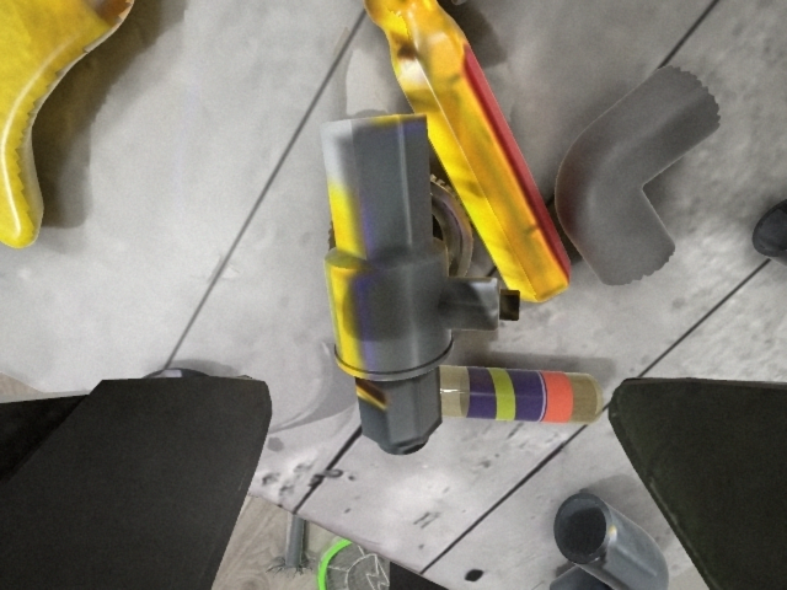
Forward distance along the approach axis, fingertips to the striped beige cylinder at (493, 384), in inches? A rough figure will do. About 2 in
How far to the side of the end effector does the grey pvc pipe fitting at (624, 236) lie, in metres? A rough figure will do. Right 0.07 m
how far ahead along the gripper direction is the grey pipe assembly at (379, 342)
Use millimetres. About 23 mm
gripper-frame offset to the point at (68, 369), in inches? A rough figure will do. Left 7 in, then down 3 in, then forward 3 in
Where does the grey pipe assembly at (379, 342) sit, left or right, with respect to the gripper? Left
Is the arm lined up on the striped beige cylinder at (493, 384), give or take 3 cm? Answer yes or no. No
